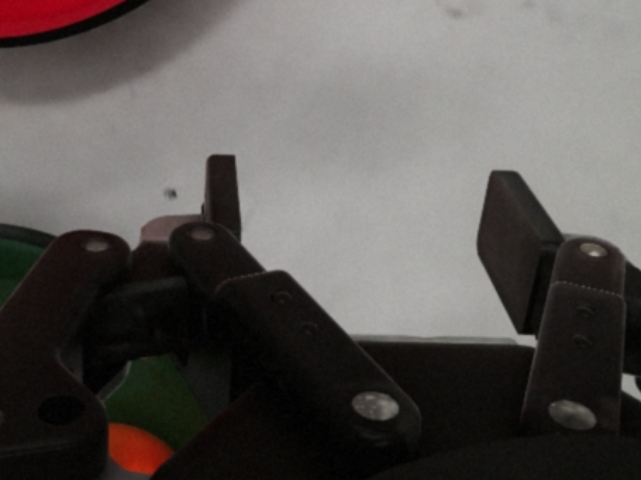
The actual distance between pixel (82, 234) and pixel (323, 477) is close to 0.066 meters.
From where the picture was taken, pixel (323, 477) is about 0.114 meters away.
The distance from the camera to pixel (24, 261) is 0.323 meters.
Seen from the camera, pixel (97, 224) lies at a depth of 0.338 meters.
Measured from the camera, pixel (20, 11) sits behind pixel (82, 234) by 0.150 meters.
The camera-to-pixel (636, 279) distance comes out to 0.173 meters.
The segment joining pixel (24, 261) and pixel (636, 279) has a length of 0.224 meters.
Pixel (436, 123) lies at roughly 0.304 meters from the camera.
